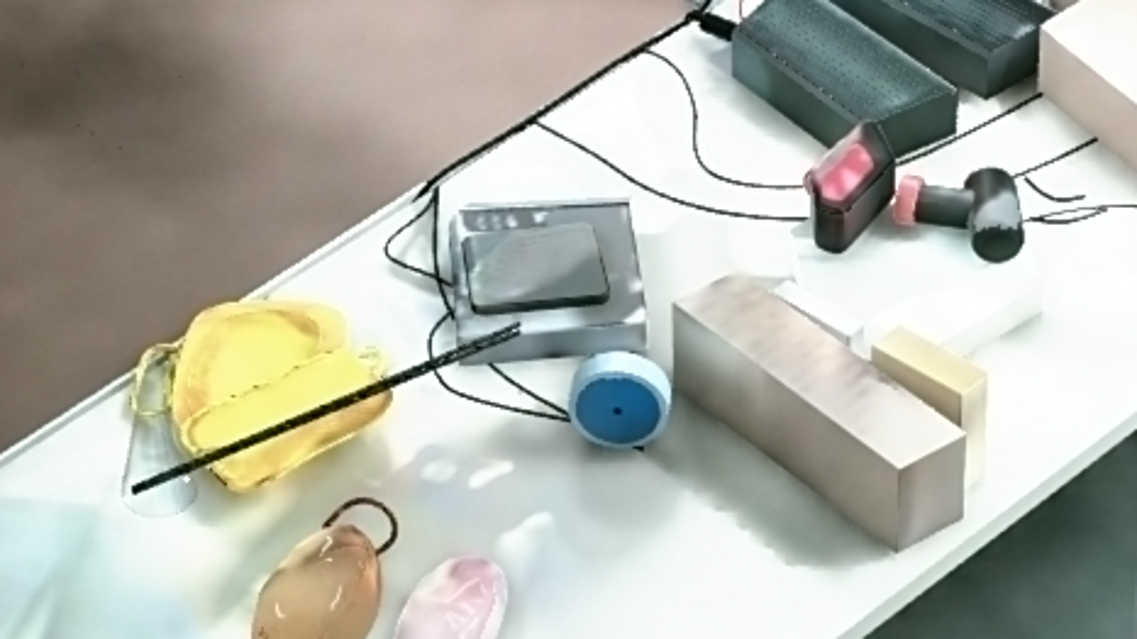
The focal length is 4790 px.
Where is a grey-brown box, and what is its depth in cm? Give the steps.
Position in the image: (794, 393)
Endpoints: (673, 300), (963, 517)
Size in the image = √((963 − 673)² + (517 − 300)²) = 362 px
Physical size ≈ 33.1 cm
Distance = focal length × physical size / size in the image = 4790 × 33.1 / 362 = 438.0 cm
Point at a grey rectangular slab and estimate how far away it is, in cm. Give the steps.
Position in the image: (525, 269)
Endpoints: (466, 278), (602, 262)
Size in the image = √((602 − 466)² + (278 − 262)²) = 137 px
Physical size ≈ 12.6 cm
Distance = focal length × physical size / size in the image = 4790 × 12.6 / 137 = 440.5 cm
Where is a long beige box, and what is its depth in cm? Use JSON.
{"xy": [1108, 52], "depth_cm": 465.7}
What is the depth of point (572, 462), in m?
4.279
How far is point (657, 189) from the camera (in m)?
4.602
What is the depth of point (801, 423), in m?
4.221
